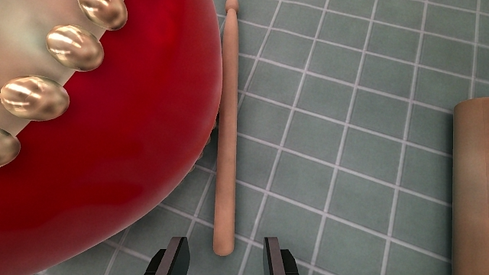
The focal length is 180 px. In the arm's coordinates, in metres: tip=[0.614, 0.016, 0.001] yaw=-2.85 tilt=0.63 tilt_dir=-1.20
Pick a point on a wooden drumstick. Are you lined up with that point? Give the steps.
Wooden drumstick: pixel (230, 134)
Spot straight below the gripper: (233, 234)
Gap right in the image ≈ -0.003 m
Gap up in the image ≈ 0.077 m
Image right, in the arm's axes = (cos(yaw), sin(yaw)) = (cos(-2.85), sin(-2.85)) = (-0.958, -0.287)
Image up, in the arm's axes = (-sin(yaw), cos(yaw)) = (0.287, -0.958)
Move = gap right × image right + gap up × image up = -0.003 × (-0.958, -0.287) + 0.077 × (0.287, -0.958) = (0.025, -0.073) m
Target = tip + move = (0.614, 0.016) + (0.025, -0.073) = (0.639, -0.057) m
Length of the move = √(0.025² + (-0.073)²) = 0.077 m
Lined up (within 0.02 m)? 0.077 ≥ 0.02, so no
